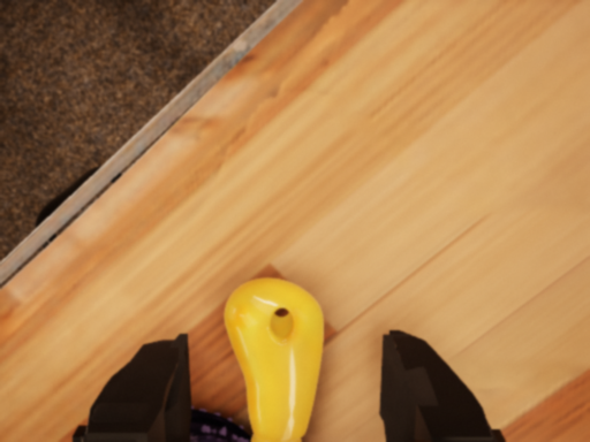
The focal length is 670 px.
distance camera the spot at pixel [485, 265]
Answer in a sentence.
The camera is separated from the spot at pixel [485, 265] by 7.6in.
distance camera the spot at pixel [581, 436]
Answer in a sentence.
The camera is separated from the spot at pixel [581, 436] by 8.3in.
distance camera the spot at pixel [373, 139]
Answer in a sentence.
The camera is separated from the spot at pixel [373, 139] by 7.1in.
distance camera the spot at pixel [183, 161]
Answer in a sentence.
The camera is separated from the spot at pixel [183, 161] by 7.2in.
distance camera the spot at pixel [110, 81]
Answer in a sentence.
The camera is separated from the spot at pixel [110, 81] by 27.4in.
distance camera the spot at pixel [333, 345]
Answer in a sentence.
The camera is separated from the spot at pixel [333, 345] by 7.9in.
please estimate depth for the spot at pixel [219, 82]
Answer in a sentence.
The distance between the lens and the spot at pixel [219, 82] is 6.9in.
